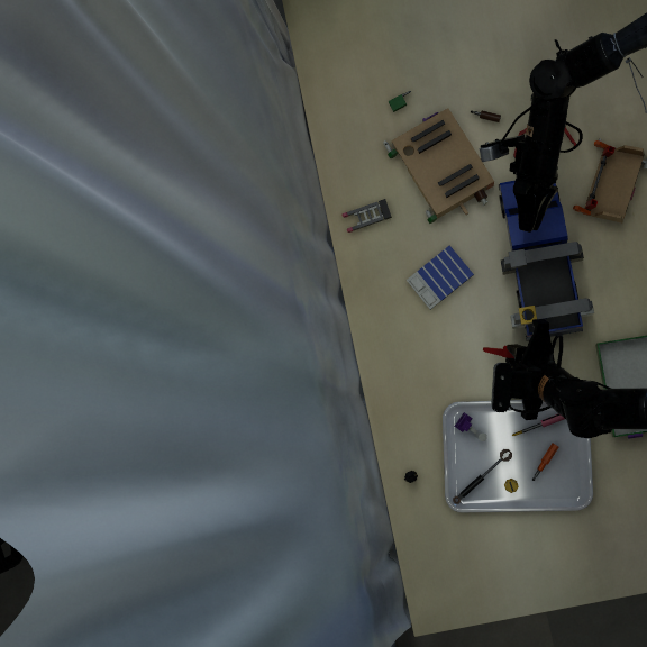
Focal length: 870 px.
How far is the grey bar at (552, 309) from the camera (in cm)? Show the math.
Real size ≈ 13.5 cm
Edge pixels: (513, 318), (591, 302)
Apparent size = √((591 − 513)² + (318 − 302)²) = 80 px
Distance from the camera = focal length × real size ÷ apparent size = 870 × 13.5 ÷ 80 = 146.8 cm
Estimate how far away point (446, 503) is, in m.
1.577
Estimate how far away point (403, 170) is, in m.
1.664
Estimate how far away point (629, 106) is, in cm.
163.2
